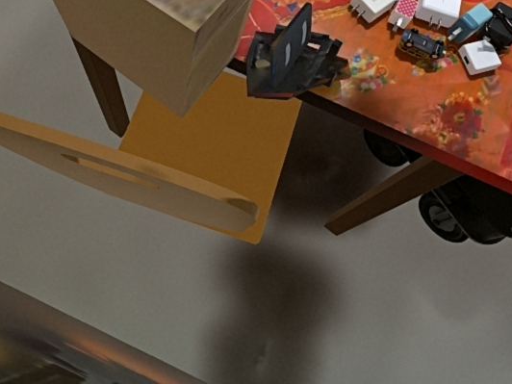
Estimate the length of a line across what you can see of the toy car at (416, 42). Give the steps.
Actual span ≈ 6.8 cm
Opposite edges: (401, 36), (444, 55)
Apparent span = sqrt((444 - 401)^2 + (55 - 36)^2) = 47 px
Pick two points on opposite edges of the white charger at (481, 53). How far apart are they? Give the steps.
Actual span ≈ 4.7 cm
Opposite edges: (478, 41), (486, 71)
Apparent span = sqrt((486 - 478)^2 + (71 - 41)^2) = 31 px
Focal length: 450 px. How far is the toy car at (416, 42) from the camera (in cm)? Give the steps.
Distance from the camera = focal length * actual span / apparent span = 450 * 6.8 / 47 = 65.1 cm
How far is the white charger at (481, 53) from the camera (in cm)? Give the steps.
Distance from the camera = focal length * actual span / apparent span = 450 * 4.7 / 31 = 68.2 cm
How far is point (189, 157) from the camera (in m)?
0.934
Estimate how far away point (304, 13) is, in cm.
54.4
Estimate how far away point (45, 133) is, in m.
0.449
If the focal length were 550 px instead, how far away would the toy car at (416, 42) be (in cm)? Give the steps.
Distance from the camera = focal length * actual span / apparent span = 550 * 6.8 / 47 = 79.6 cm
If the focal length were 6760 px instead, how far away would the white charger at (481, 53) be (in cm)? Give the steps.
Distance from the camera = focal length * actual span / apparent span = 6760 * 4.7 / 31 = 1024.9 cm
